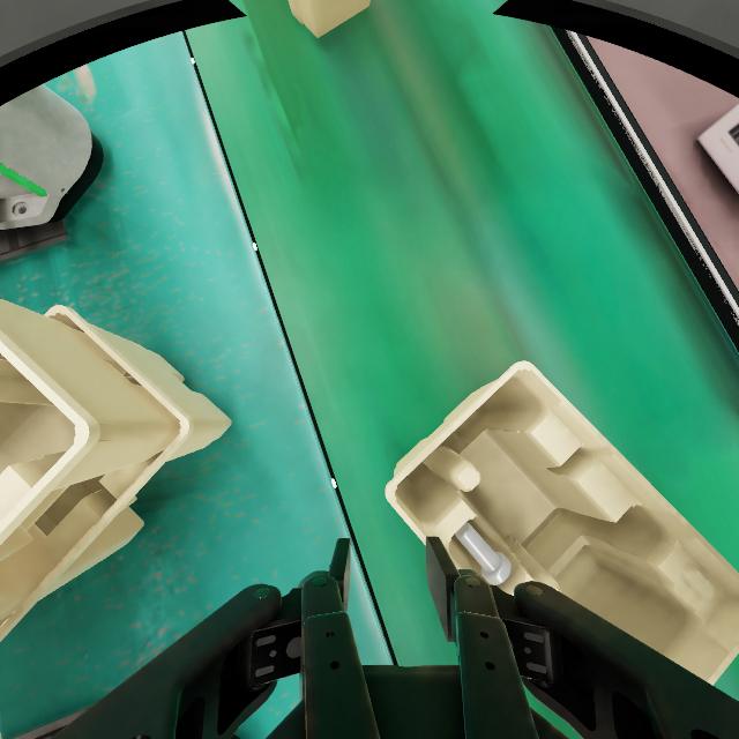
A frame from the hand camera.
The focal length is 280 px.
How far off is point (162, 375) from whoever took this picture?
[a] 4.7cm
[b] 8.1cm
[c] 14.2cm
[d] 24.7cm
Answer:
d
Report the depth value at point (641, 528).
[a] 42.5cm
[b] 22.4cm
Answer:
b
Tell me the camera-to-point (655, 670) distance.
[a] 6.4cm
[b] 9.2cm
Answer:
a
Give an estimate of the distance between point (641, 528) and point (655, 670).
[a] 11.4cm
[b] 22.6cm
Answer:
b
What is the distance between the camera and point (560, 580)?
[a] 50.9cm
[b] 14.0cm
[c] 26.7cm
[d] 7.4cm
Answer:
c
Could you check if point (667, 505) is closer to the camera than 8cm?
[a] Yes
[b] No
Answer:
b
